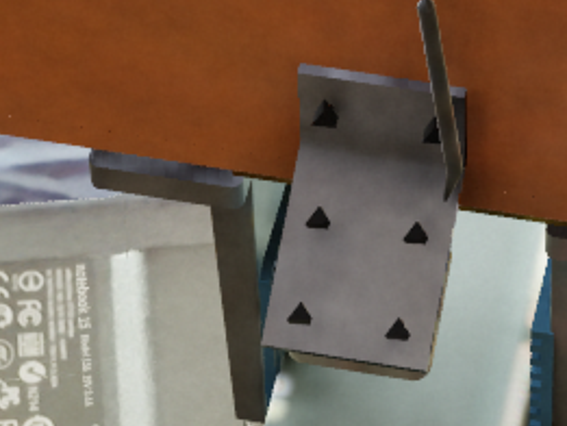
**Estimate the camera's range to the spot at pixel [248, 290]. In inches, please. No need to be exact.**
33

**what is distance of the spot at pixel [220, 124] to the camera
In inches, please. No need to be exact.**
31

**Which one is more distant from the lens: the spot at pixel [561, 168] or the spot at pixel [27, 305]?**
spot at pixel [27, 305]

